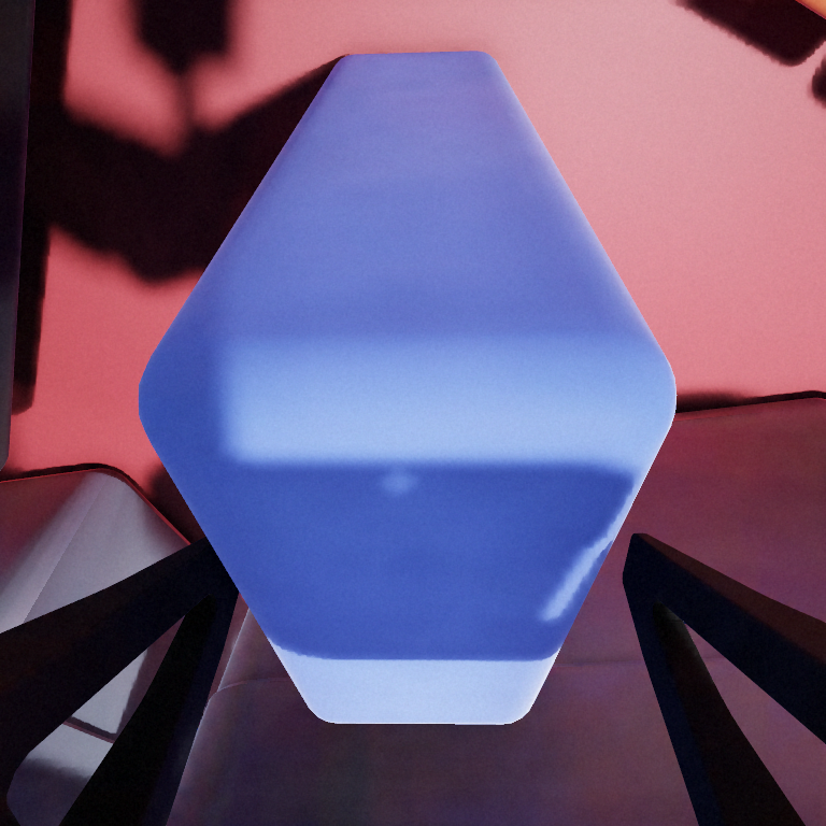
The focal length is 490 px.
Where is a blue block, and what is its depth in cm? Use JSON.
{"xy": [296, 401], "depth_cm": 6.0}
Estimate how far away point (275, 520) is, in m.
0.073
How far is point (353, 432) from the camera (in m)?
0.061
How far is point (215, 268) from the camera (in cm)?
7.9
